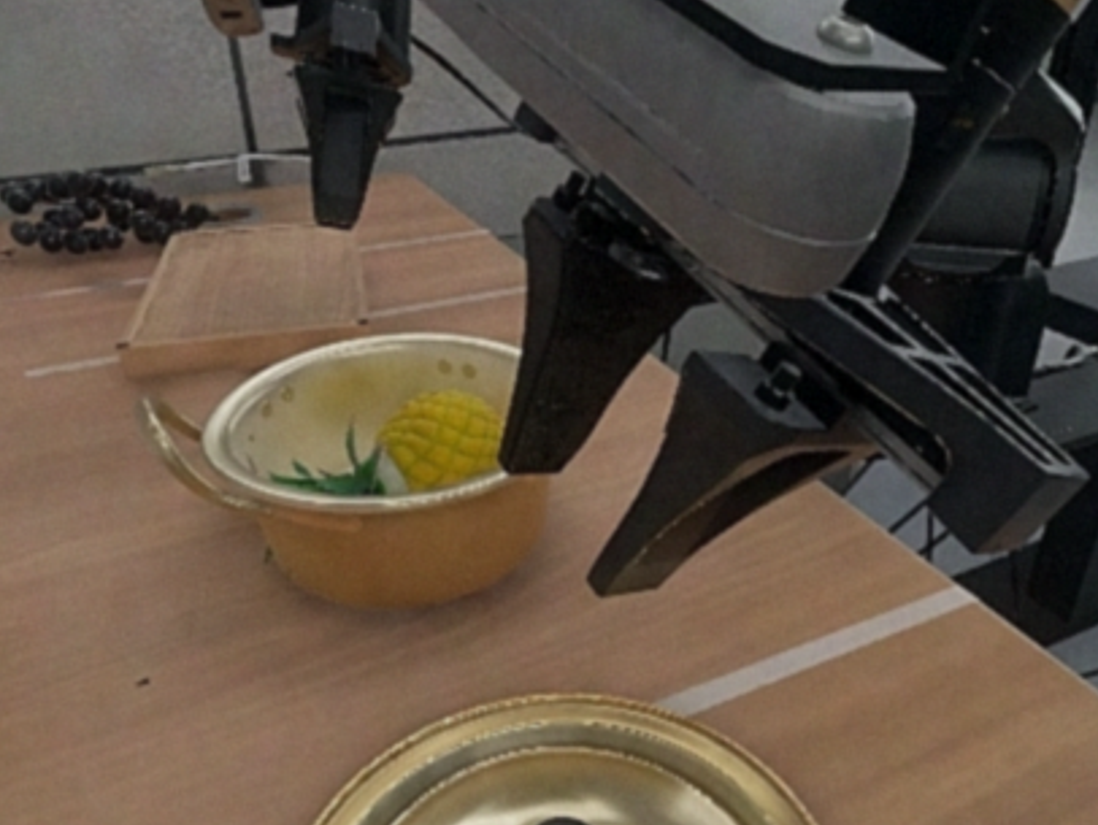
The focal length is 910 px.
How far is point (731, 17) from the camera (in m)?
0.101
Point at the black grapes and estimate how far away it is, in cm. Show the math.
Location: (155, 215)
Edge pixels: (100, 173), (107, 248)
Size in the image = sqrt((107 - 100)^2 + (248 - 173)^2) = 75 px
Real size: about 6.6 cm
Depth = focal length * real size / size in the image = 910 * 6.6 / 75 = 80.1 cm
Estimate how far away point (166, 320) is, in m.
0.623
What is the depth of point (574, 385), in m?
0.237
